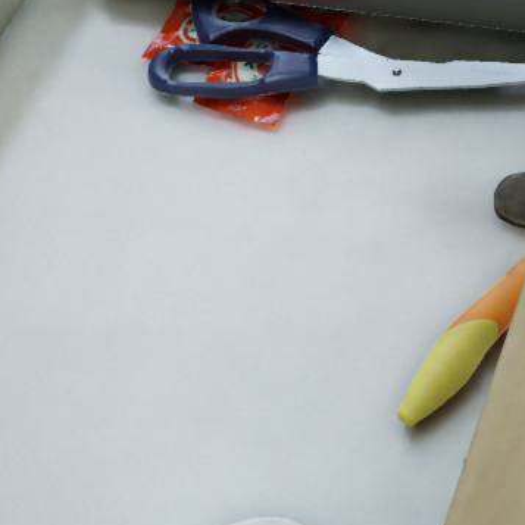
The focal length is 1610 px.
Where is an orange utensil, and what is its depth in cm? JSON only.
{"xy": [474, 325], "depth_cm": 58.7}
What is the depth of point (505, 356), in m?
0.36
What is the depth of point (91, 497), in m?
0.58
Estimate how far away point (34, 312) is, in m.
0.65
